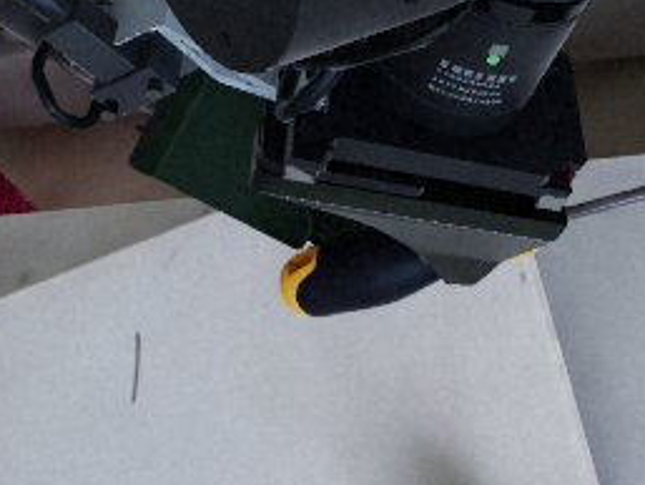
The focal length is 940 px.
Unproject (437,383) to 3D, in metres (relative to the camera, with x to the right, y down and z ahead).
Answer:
(0.063, 0.076, 0.515)

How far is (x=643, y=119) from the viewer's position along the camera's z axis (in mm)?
1128

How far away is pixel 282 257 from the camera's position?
0.59 metres

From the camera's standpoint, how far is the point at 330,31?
0.570ft

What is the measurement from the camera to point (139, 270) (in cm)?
63.7

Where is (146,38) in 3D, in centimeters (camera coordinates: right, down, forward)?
(-4.8, -5.8, 27.3)

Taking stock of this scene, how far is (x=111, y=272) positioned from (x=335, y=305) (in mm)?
299

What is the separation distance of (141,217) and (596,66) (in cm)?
67.7

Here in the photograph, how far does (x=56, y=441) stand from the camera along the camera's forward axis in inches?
24.79

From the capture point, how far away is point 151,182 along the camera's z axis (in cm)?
157.4

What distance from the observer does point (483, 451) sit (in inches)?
19.38

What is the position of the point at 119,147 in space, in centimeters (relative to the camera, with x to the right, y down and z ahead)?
(-33.6, -16.6, 167.0)

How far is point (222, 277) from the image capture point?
0.60 metres

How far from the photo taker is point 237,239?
0.61 meters
